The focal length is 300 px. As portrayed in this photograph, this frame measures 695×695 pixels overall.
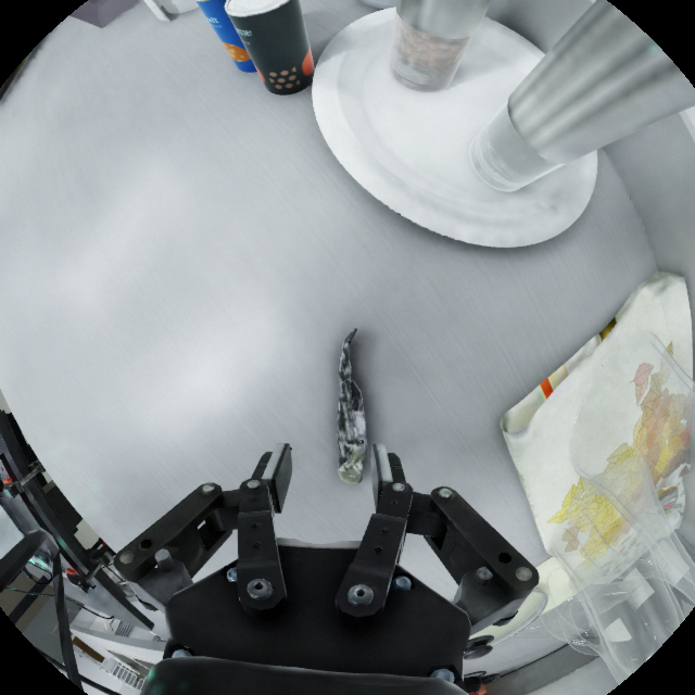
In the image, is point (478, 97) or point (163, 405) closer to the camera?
point (478, 97)

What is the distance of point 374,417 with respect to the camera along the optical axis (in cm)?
21.1

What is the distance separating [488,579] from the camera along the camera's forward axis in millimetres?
63

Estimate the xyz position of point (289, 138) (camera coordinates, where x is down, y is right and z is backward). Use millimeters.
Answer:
(-147, -41, -171)

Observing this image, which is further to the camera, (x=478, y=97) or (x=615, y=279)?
(x=615, y=279)

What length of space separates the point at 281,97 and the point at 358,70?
60 mm

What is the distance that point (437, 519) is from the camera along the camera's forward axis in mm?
100

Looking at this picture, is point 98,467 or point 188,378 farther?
point 98,467

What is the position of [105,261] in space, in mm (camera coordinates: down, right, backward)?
(-75, -209, -192)

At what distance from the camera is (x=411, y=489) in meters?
0.110

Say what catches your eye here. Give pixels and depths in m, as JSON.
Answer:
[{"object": "cylindrical container", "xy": [417, 70], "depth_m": 0.131}, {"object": "patterned cloth", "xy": [551, 487], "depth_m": 0.218}]

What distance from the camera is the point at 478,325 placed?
0.195m

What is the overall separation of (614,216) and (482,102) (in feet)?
0.492

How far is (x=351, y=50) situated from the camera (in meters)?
0.138

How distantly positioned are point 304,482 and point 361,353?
0.118 metres

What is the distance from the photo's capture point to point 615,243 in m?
0.175

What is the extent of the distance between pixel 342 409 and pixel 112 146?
0.312m

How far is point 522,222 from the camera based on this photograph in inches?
6.33
